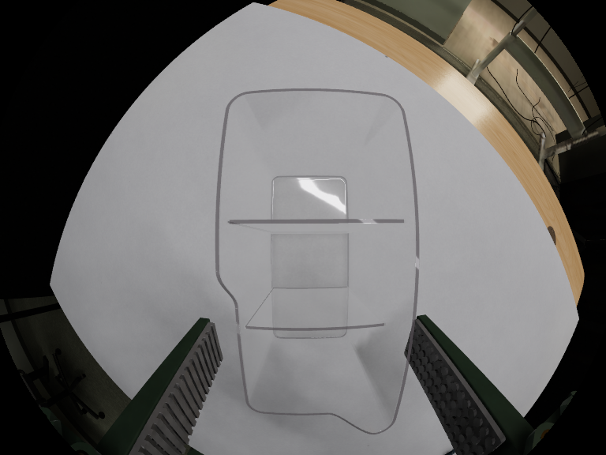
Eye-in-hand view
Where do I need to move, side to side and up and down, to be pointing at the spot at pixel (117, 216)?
That's 18.8 cm left and 4.6 cm up.
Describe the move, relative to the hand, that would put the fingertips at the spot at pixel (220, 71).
8.8 cm left, 18.8 cm up and 11.0 cm forward, relative to the hand.
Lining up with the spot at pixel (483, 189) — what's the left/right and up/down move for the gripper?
You'd go 17.3 cm right and 7.2 cm up.
